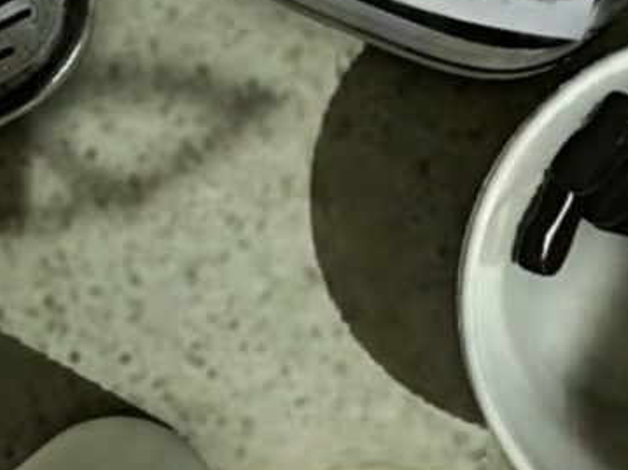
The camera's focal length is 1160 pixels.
[request] For the spot at (91, 462) and the spot at (322, 221), whose distance to the camera is larger?
[a] the spot at (322, 221)
[b] the spot at (91, 462)
[reply] [a] the spot at (322, 221)
[request] What is the direct line distance between the spot at (95, 93) and the spot at (91, 462)?
[a] 192 mm
[b] 135 mm
[reply] [b] 135 mm
[request] What depth would a depth sensor at the camera report for the spot at (438, 151)?
[a] 197 mm
[b] 97 mm
[c] 403 mm
[d] 47 mm
[reply] [c] 403 mm
